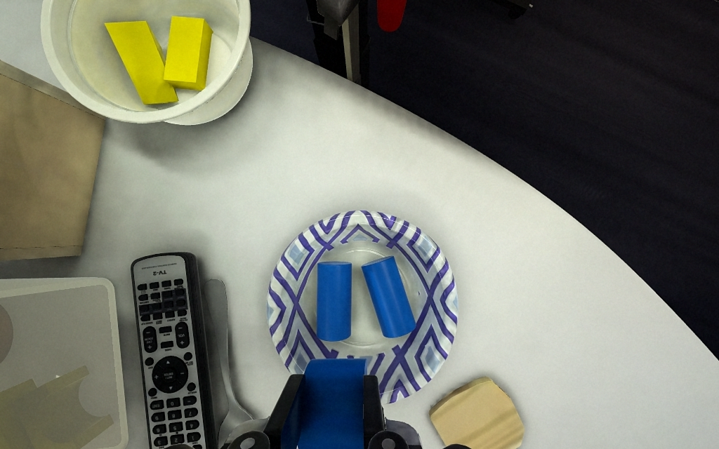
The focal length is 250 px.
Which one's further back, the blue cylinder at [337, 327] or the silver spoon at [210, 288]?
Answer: The silver spoon.
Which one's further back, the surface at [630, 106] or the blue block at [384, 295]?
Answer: The surface at [630, 106].
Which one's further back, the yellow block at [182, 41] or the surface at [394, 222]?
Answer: The yellow block at [182, 41].
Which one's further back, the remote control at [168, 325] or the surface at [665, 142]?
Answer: The surface at [665, 142].
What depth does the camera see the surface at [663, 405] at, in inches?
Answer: 8.9in.
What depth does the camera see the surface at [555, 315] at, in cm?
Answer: 23.0cm.
